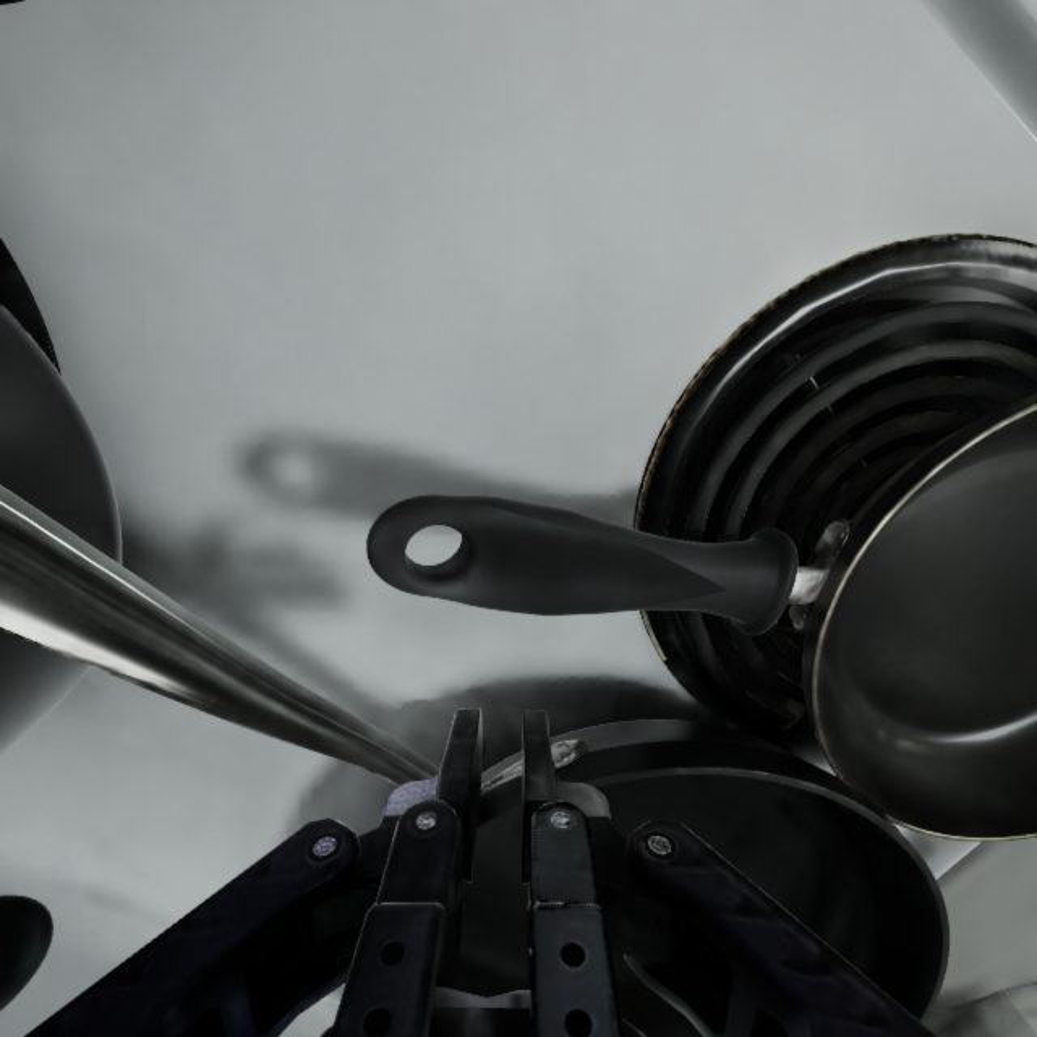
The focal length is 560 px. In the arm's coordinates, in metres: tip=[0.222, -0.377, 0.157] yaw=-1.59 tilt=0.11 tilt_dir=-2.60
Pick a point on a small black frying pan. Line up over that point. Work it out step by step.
Small black frying pan: at (950, 707)
Where the gripper would land: (494, 586)
Error right in the picture ≈ 0.214 m
Error up in the picture ≈ -0.062 m
Picture right, in the arm's axes = (cos(yaw), sin(yaw)) = (cos(-1.59), sin(-1.59)) = (-0.019, -1.000)
Picture up, in the arm's axes = (-sin(yaw), cos(yaw)) = (1.000, -0.019)
Move = error right × picture right + error up × picture up = 0.214 × (-0.019, -1.000) + (-0.062) × (1.000, -0.019) = (-0.066, -0.213) m
Target = tip + move = (0.222, -0.377) + (-0.066, -0.213) = (0.156, -0.590) m
Length of the move = √((-0.066)² + (-0.213)²) = 0.223 m
Lined up already (within 0.02 m)? 0.223 ≥ 0.02, so no
